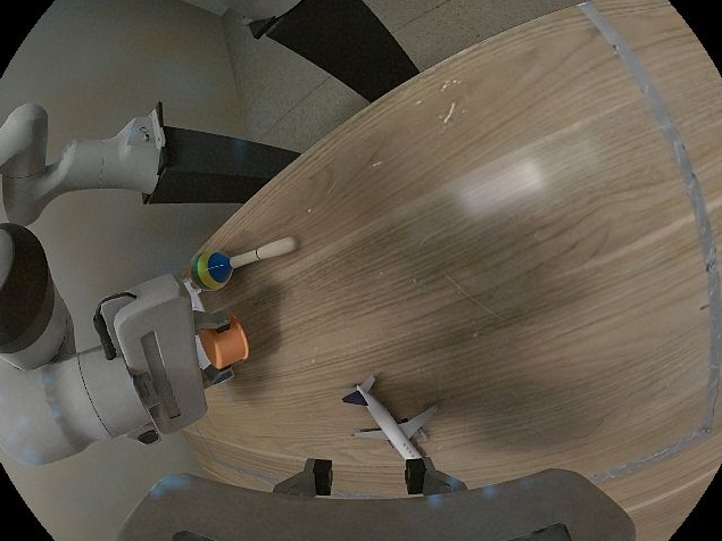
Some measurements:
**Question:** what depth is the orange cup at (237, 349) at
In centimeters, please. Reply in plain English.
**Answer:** Around 27.8cm.

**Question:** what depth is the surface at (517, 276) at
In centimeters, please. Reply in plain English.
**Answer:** Around 20.6cm.

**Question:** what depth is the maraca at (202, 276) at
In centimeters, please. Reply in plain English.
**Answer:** Around 33.9cm.

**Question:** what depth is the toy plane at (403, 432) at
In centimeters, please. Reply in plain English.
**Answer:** Around 26.8cm.

